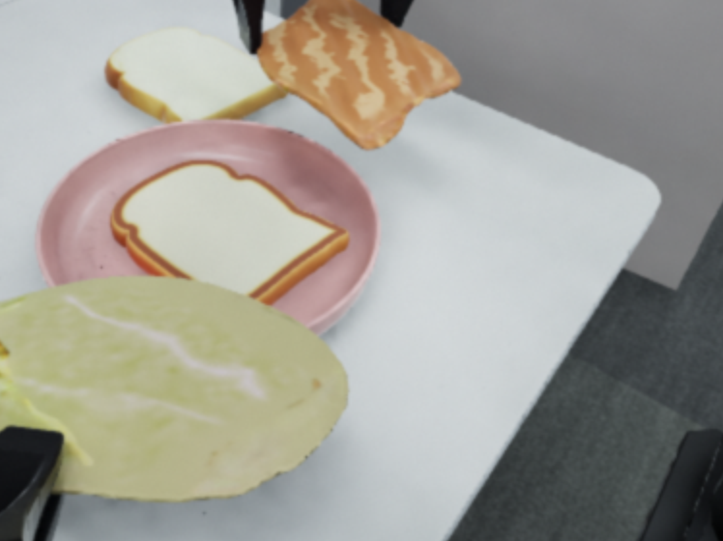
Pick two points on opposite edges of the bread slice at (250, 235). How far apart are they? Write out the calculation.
Actual size ≈ 14.6 cm
Opposite edges: (117, 202), (334, 256)
Size in pixels = √((334 - 117)² + (256 - 202)²) = 224 px
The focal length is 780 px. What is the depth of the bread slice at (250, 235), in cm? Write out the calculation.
Distance from the camera = focal length · actual size / size in pixels = 780 · 14.6 / 224 = 50.8 cm
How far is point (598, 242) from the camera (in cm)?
53.9
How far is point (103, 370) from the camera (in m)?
0.311
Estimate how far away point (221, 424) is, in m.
0.287
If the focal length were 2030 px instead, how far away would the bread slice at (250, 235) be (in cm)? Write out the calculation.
Distance from the camera = focal length · actual size / size in pixels = 2030 · 14.6 / 224 = 132.3 cm
